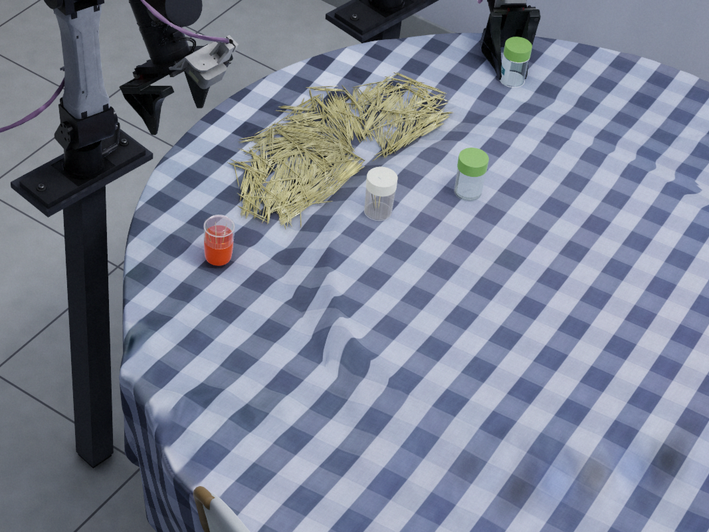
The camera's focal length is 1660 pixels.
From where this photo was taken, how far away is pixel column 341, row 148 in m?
about 2.89 m
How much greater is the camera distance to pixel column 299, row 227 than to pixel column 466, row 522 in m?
about 0.40 m
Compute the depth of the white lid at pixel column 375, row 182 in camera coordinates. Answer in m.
about 2.68 m
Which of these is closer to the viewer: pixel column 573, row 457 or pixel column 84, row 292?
pixel column 573, row 457
